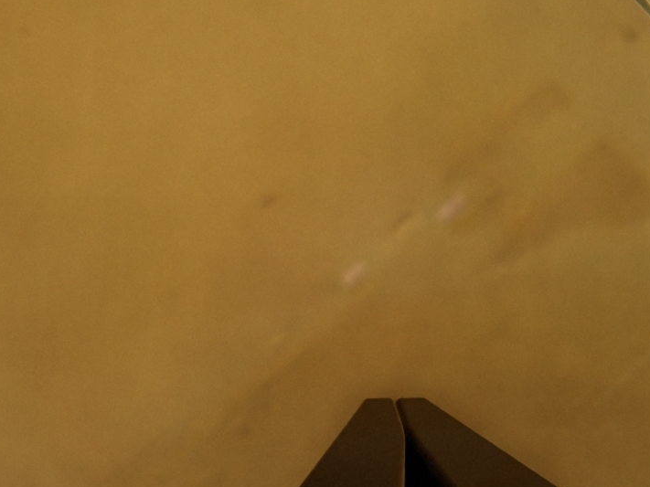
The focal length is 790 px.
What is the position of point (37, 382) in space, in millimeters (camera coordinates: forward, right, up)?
(141, -52, -25)

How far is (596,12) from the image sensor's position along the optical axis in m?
0.148

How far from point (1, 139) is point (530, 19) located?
101 mm

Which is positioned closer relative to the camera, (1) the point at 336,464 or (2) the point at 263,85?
(1) the point at 336,464

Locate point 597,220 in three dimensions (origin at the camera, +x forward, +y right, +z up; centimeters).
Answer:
(14.5, 5.0, 0.4)

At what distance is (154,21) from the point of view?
14.7cm

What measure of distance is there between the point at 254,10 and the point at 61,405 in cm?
8.1

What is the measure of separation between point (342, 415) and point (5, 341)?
0.205 ft

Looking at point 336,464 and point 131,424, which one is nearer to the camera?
point 336,464

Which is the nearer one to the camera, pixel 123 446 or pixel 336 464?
pixel 336 464

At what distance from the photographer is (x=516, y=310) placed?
0.143m

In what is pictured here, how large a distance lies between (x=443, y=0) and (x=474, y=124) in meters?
0.024

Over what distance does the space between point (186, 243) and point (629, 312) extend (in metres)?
0.082

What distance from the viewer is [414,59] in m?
0.147

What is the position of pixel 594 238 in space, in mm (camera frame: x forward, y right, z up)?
(144, 50, 1)

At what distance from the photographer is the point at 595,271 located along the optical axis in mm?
144

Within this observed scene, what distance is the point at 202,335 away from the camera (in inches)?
5.61

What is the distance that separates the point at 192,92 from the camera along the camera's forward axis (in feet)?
0.480

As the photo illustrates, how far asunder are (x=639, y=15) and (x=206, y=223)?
0.090 metres

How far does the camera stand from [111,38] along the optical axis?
147mm

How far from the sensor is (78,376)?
0.142m
